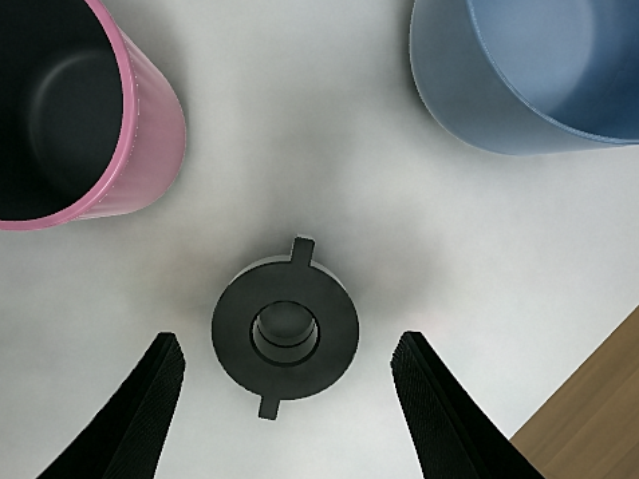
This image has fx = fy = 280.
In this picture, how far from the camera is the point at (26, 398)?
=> I'd estimate 142 mm.
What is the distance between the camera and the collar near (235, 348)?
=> Looks like 124 mm.
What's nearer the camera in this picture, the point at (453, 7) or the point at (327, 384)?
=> Going with the point at (453, 7).
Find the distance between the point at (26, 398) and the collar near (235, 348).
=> Roughly 141 mm.
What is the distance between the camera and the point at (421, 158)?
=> It's roughly 149 mm from the lens.
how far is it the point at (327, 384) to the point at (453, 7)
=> I'd say 149 mm.
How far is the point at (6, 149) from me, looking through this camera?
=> Looks like 111 mm.
